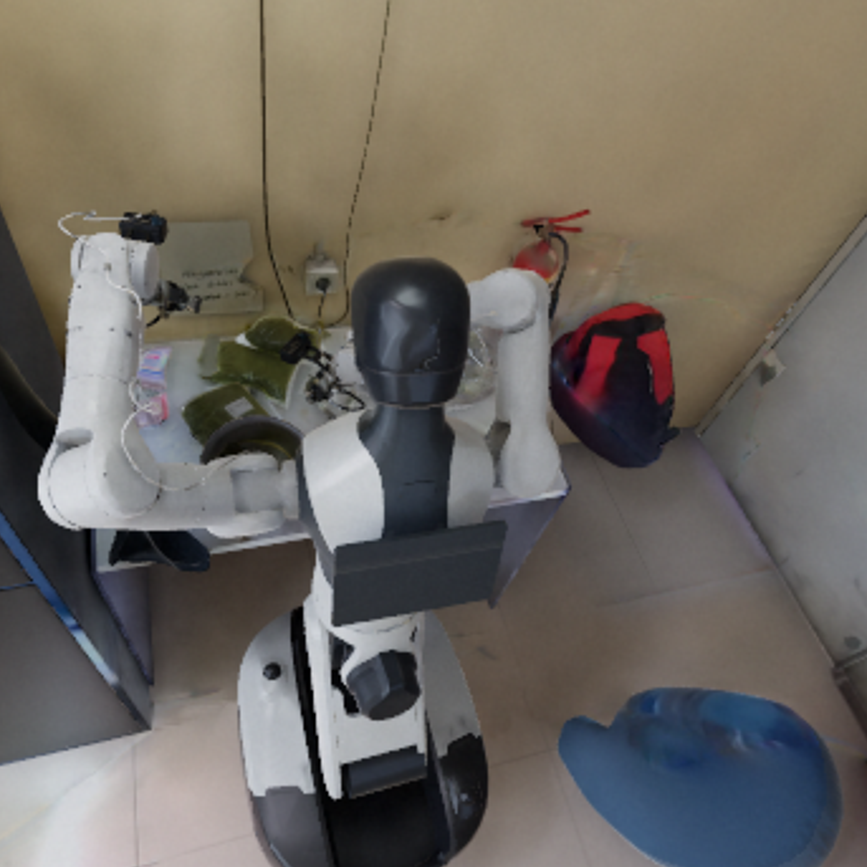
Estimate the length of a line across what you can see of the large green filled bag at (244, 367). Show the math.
Actual span ~ 23.0 cm
Endpoints: (202, 354), (288, 381)
Span in pixels = sqrt((288 - 202)**2 + (381 - 354)**2) = 90 px
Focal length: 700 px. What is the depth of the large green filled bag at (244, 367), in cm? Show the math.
Depth = focal length * actual span / span in pixels = 700 * 23.0 / 90 = 178.9 cm
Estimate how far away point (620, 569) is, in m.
2.590
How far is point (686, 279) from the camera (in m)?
2.214
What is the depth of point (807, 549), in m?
2.532
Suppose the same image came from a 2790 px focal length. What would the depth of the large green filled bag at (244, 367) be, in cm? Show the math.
Depth = focal length * actual span / span in pixels = 2790 * 23.0 / 90 = 713.0 cm
